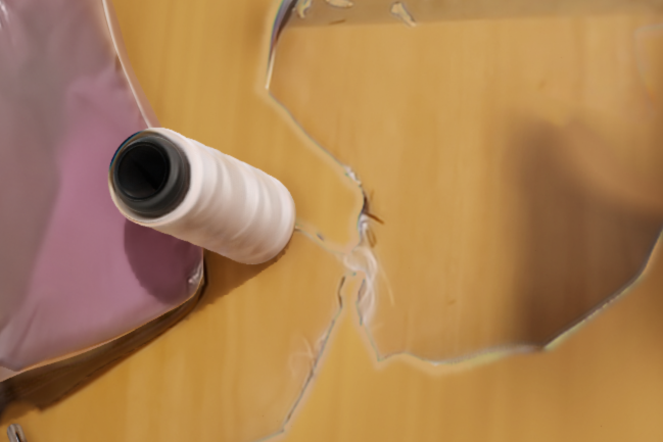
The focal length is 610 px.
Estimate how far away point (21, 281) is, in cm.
24.9
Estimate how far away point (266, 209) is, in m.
0.29
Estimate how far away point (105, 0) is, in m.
0.32
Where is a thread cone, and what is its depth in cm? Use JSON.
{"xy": [187, 194], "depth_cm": 22.9}
